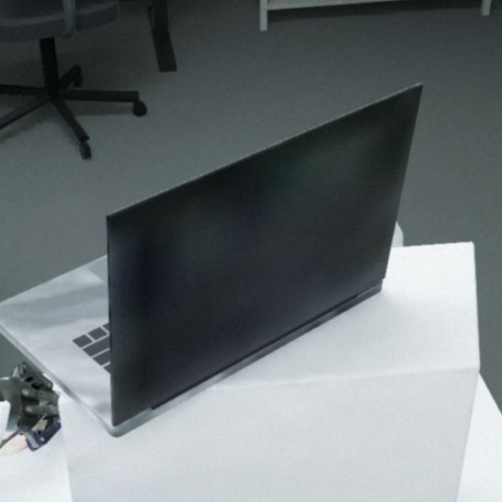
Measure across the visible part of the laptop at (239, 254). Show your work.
Physical span ~ 42.9 cm
Endpoints: (38, 367), (408, 161)
Apparent span = sqrt((408 - 38)**2 + (367 - 161)**2) = 423 px
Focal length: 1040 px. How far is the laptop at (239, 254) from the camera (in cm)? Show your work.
Distance from the camera = focal length * physical span / apparent span = 1040 * 42.9 / 423 = 105.5 cm
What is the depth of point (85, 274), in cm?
118.5
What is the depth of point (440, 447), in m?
1.13
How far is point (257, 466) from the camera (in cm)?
111.6
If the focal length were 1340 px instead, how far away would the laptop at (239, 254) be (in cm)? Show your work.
Distance from the camera = focal length * physical span / apparent span = 1340 * 42.9 / 423 = 135.9 cm
